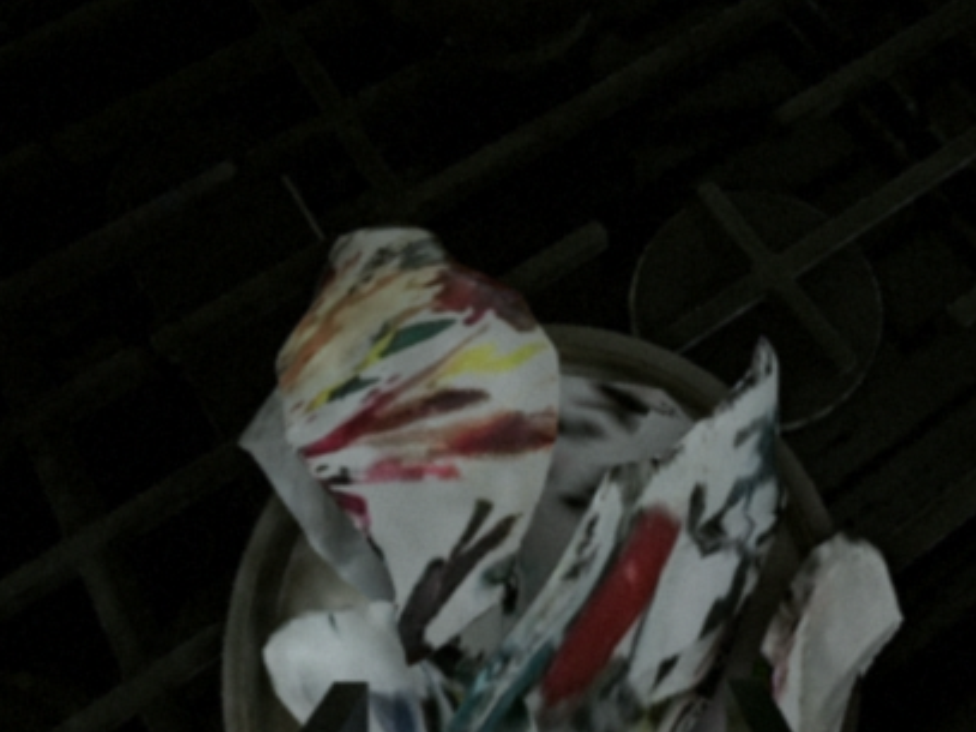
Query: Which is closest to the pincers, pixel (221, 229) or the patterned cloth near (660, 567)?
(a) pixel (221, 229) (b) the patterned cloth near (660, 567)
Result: b
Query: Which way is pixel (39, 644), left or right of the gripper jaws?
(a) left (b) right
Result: a
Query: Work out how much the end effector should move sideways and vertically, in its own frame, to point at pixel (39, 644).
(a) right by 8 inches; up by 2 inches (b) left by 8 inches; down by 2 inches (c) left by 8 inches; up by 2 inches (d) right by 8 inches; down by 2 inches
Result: b
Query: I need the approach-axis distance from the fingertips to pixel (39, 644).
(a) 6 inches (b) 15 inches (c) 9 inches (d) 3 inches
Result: a
